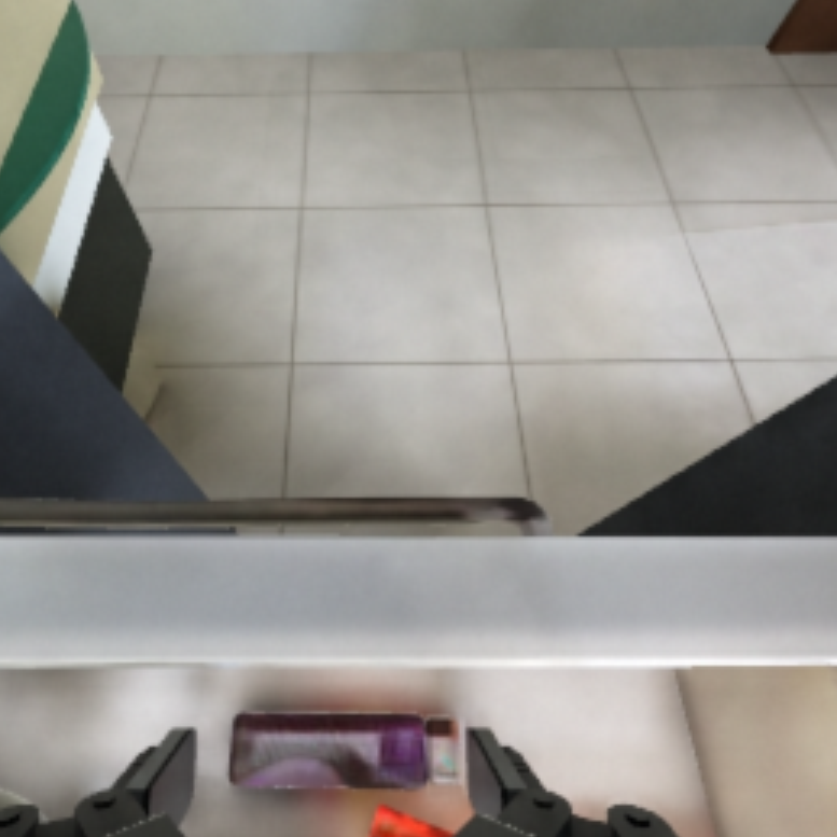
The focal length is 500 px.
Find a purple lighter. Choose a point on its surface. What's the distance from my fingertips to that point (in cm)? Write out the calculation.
Where the fingertips would meet: at (331, 751), depth ≈ 16.3 cm
Purple lighter: at (315, 751), depth ≈ 16.6 cm
Ahead = object depth − fingertip depth = 16.6 − 16.3 = 0.3 cm
Right of the fingertips ≈ -0.6 cm
Down from the fingertips ≈ 0.2 cm
Straight-line distance = √(ahead² + right² + down²) = √(0.3² + (-0.6)² + 0.2²) = 0.7 cm
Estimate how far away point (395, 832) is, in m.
0.160
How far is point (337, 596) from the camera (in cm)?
7.7
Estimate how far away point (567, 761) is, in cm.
17.5
